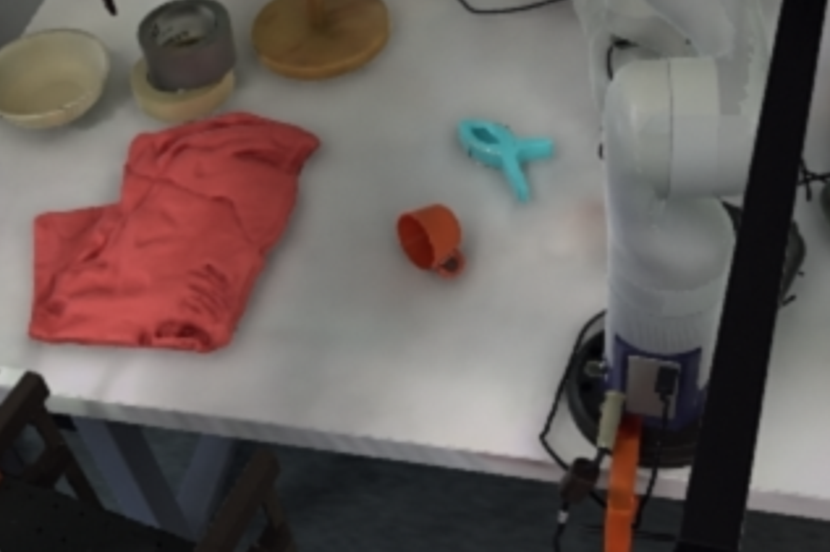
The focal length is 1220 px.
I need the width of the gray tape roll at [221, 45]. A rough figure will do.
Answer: Roughly 0.1 m.
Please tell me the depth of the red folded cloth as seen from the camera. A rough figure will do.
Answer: Roughly 1.3 m.
